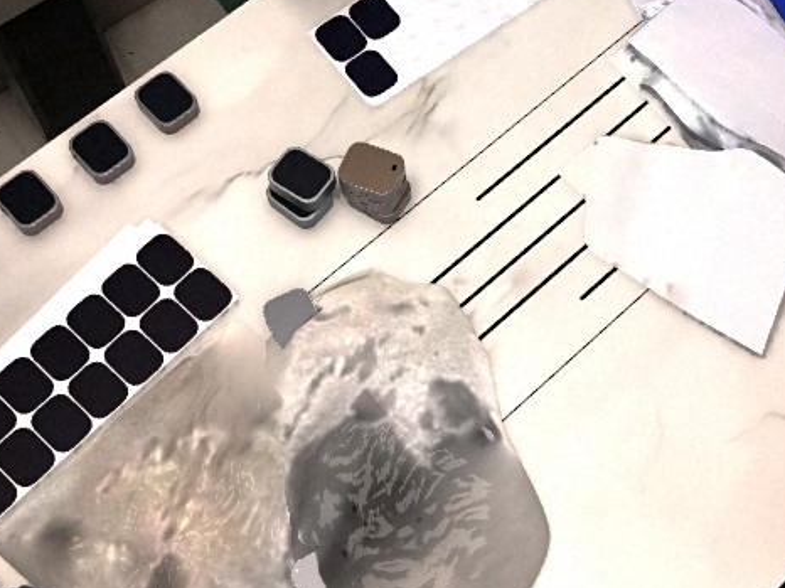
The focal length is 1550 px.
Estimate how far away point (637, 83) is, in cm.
159.3
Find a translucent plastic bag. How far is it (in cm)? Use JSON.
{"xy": [465, 524], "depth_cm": 134.7}
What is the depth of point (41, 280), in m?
1.479
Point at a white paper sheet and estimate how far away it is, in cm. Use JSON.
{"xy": [755, 216], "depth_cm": 148.1}
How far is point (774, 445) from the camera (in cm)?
141.4
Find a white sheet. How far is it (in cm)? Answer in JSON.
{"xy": [710, 27], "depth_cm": 159.2}
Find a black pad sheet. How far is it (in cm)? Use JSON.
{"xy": [106, 368], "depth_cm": 143.1}
